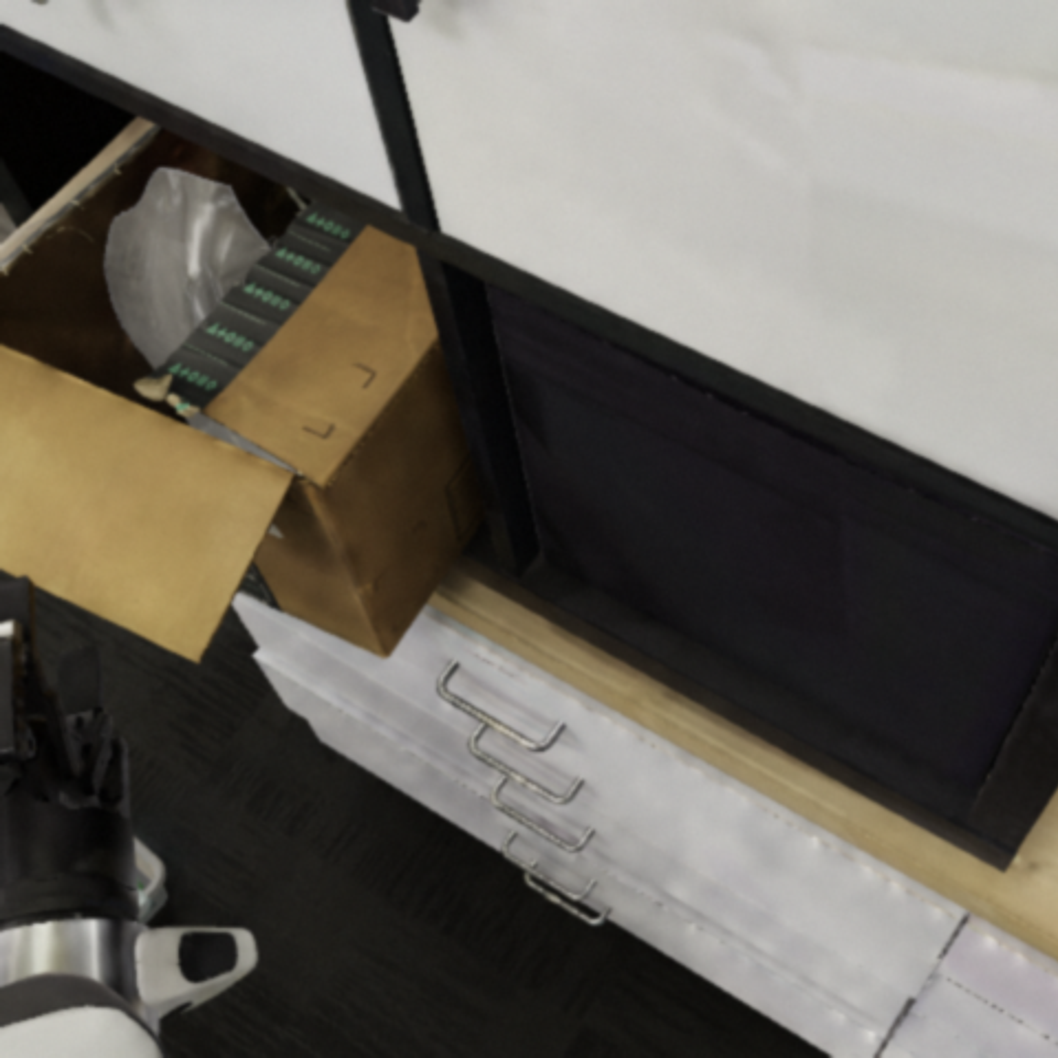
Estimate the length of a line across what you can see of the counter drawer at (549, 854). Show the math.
Real size ≈ 75.2 cm
Edges: (273, 687), (876, 1051)
Size in the image = √((876 − 273)² + (1051 − 687)²) = 704 px
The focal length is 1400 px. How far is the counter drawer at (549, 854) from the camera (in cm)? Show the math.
Depth = focal length × real size / size in the image = 1400 × 75.2 / 704 = 149.5 cm
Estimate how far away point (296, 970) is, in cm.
170.5
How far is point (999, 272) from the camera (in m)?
0.486
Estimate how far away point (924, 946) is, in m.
1.023
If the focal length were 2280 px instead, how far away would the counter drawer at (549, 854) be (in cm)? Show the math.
Depth = focal length × real size / size in the image = 2280 × 75.2 / 704 = 243.5 cm
